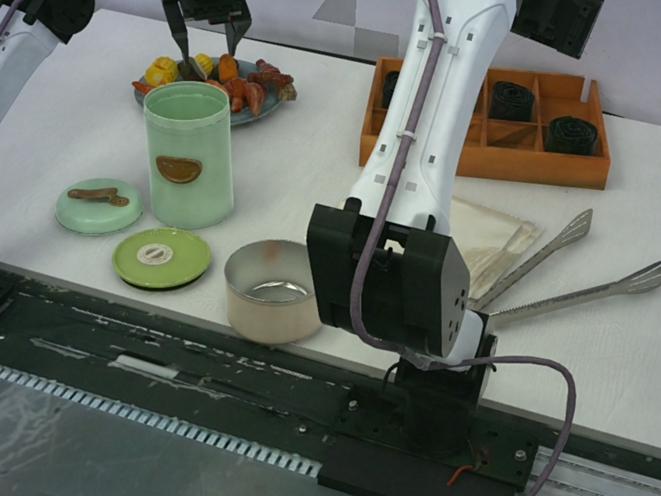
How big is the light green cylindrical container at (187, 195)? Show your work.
True size ≈ 18.8 cm
Edge pixels: (185, 81), (190, 229)
Size in the image = √((190 − 185)² + (229 − 81)²) = 148 px
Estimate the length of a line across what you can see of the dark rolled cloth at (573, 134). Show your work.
True size ≈ 6.9 cm
Edge pixels: (547, 132), (597, 137)
Size in the image = √((597 − 547)² + (137 − 132)²) = 50 px
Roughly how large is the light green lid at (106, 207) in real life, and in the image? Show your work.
True size ≈ 11.0 cm
Edge pixels: (55, 207), (143, 207)
Size in the image = 143 − 55 = 88 px
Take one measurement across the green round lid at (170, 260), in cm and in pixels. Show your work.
True size ≈ 11.6 cm
Edge pixels: (111, 260), (210, 260)
Size in the image = 210 − 111 = 99 px
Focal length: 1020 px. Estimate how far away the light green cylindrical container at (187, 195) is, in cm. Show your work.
Distance = focal length × true size / size in the image = 1020 × 18.8 / 148 = 129.6 cm
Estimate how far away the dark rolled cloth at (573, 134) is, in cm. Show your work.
Distance = focal length × true size / size in the image = 1020 × 6.9 / 50 = 140.8 cm
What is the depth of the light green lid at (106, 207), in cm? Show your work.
Distance = focal length × true size / size in the image = 1020 × 11.0 / 88 = 127.5 cm
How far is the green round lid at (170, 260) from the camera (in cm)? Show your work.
Distance = focal length × true size / size in the image = 1020 × 11.6 / 99 = 119.5 cm
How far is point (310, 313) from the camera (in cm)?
112.5
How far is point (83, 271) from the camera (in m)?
1.224
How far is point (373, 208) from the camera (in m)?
0.639
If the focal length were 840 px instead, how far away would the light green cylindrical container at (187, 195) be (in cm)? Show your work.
Distance = focal length × true size / size in the image = 840 × 18.8 / 148 = 106.7 cm
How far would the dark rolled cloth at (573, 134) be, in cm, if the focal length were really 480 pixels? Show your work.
Distance = focal length × true size / size in the image = 480 × 6.9 / 50 = 66.2 cm
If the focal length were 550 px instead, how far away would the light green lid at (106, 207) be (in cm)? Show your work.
Distance = focal length × true size / size in the image = 550 × 11.0 / 88 = 68.8 cm
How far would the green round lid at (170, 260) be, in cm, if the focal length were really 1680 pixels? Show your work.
Distance = focal length × true size / size in the image = 1680 × 11.6 / 99 = 196.8 cm
